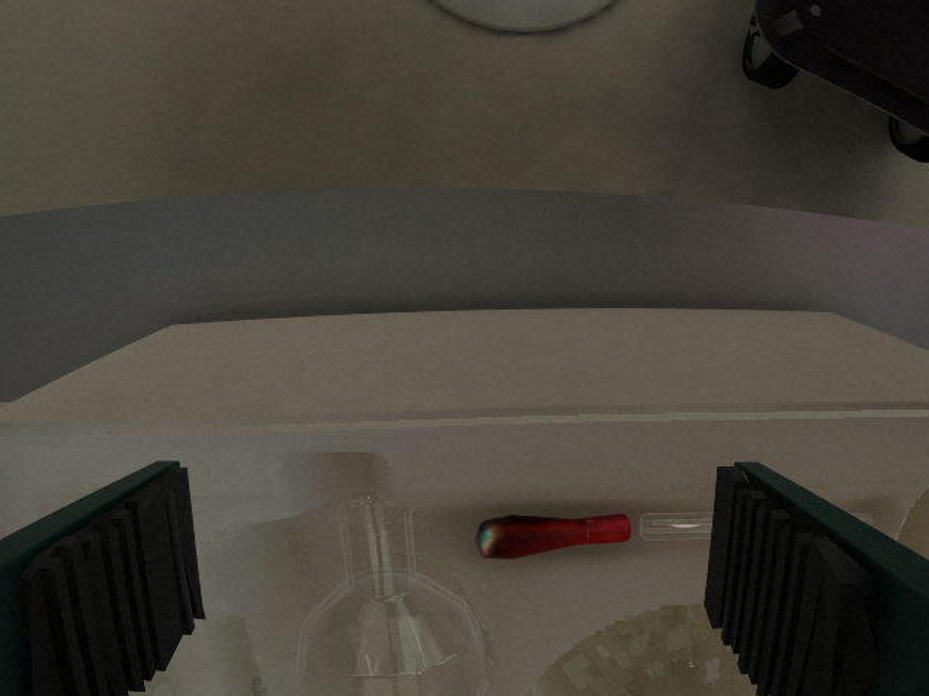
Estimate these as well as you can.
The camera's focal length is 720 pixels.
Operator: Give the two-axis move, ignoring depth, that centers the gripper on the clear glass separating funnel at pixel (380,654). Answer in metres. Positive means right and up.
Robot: (-0.022, -0.052)
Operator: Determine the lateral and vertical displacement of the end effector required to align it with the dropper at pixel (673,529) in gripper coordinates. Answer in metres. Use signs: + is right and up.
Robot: (0.053, -0.022)
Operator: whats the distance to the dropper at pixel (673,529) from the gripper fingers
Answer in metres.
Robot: 0.090
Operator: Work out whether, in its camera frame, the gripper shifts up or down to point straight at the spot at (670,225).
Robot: up
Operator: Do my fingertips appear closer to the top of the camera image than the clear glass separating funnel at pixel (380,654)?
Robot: yes
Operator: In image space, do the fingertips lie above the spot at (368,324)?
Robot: no
